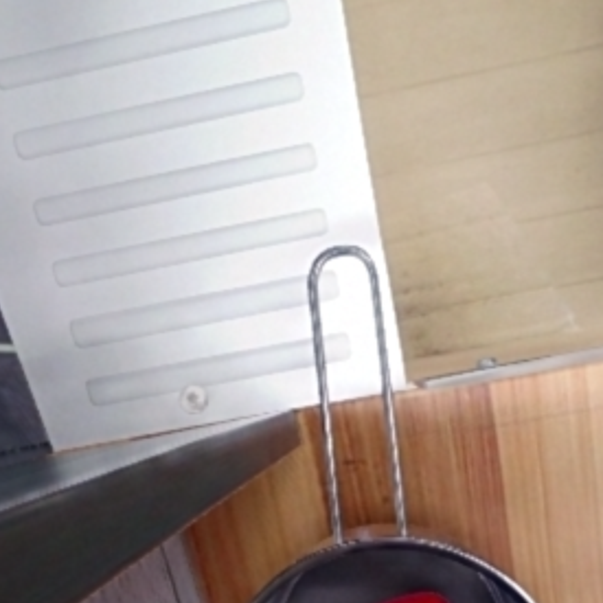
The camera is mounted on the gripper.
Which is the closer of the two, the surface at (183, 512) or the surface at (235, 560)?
The surface at (183, 512)
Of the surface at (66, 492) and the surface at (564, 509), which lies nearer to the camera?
The surface at (66, 492)
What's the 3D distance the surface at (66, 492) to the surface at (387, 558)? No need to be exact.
About 0.11 m
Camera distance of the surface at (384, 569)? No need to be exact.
About 0.12 m
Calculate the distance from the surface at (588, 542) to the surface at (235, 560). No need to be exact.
About 0.12 m
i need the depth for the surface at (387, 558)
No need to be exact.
About 0.12 m
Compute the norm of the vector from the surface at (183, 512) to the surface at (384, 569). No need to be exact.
About 0.09 m
